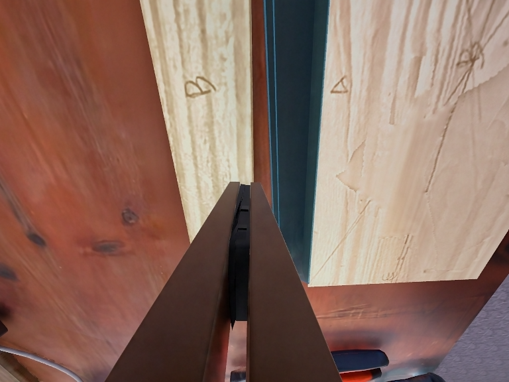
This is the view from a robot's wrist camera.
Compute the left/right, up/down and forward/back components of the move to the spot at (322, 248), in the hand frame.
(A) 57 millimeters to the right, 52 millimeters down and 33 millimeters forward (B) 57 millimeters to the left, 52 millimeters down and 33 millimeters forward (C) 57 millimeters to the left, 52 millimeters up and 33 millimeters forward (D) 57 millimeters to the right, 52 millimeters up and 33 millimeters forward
(A)
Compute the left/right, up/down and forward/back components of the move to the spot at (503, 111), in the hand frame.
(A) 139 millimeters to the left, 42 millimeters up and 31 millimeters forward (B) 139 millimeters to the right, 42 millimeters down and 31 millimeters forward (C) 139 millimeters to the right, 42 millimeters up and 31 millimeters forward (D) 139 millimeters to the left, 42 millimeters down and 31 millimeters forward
(C)
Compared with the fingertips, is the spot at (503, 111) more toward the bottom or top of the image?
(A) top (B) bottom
(A)
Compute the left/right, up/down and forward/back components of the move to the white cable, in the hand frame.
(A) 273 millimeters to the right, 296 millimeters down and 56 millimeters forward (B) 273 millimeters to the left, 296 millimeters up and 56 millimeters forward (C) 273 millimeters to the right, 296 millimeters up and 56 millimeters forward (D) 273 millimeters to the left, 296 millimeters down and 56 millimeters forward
(D)
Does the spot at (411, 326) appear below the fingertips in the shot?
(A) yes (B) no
(A)
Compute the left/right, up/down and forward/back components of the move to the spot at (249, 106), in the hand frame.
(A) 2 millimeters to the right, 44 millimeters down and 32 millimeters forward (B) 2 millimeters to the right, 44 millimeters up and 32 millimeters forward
(B)
